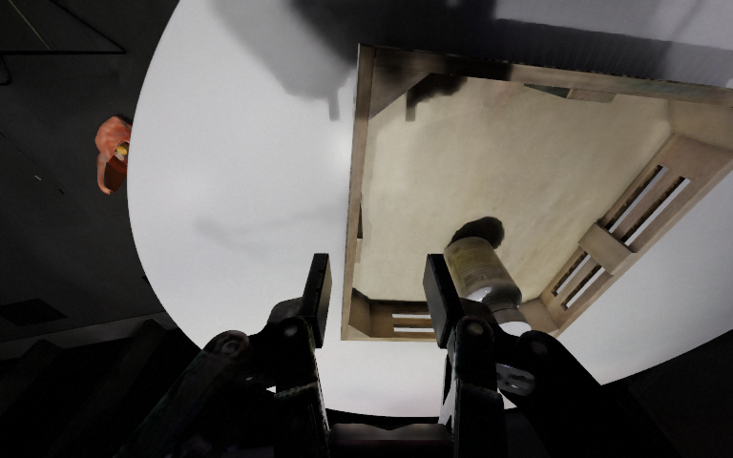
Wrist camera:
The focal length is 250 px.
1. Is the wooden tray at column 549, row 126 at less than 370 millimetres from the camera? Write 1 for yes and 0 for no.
1
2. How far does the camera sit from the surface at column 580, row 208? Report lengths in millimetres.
~264 millimetres
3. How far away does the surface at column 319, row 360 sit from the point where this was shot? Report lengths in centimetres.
~44.9 centimetres
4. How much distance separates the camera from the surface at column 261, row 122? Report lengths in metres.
~0.205 metres
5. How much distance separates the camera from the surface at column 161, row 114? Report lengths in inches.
~7.8 inches
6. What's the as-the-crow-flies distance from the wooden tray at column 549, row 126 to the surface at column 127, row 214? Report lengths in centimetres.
~194.5 centimetres
